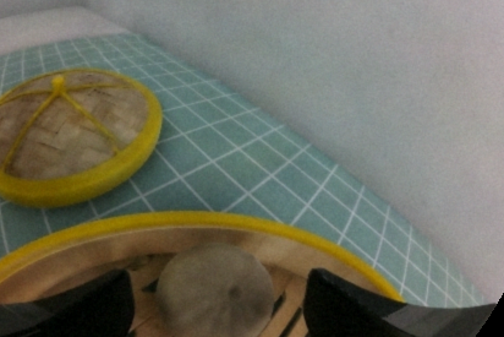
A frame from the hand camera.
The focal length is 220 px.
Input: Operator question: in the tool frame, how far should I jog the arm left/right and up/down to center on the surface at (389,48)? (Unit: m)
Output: Shift 0.192 m to the right and 0.162 m up.
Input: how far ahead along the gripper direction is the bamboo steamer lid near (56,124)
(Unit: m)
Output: About 0.083 m.
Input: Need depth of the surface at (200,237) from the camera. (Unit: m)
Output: The surface at (200,237) sits about 0.101 m away.
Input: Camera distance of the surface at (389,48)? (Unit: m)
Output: 0.183 m.
